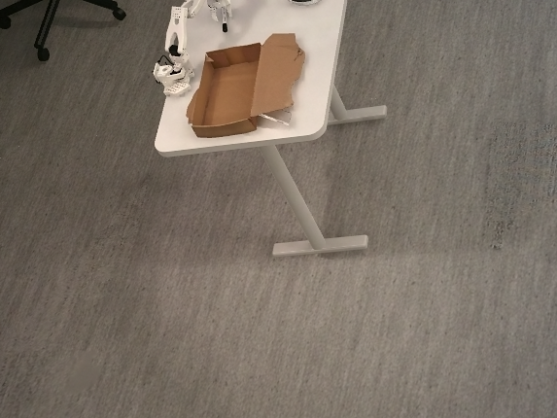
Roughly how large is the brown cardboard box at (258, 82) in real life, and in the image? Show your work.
True span ≈ 33.5 cm
Edge pixels: (192, 96), (300, 75)
Span in the image = √((300 − 192)² + (96 − 75)²) = 110 px
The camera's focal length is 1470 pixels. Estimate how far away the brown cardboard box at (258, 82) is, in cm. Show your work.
Depth = focal length × true span ÷ span in the image = 1470 × 33.5 ÷ 110 = 447.7 cm
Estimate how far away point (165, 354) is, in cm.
496.2
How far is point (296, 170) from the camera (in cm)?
527.4
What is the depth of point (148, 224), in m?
5.382
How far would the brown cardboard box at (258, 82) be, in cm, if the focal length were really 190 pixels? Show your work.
Depth = focal length × true span ÷ span in the image = 190 × 33.5 ÷ 110 = 57.9 cm
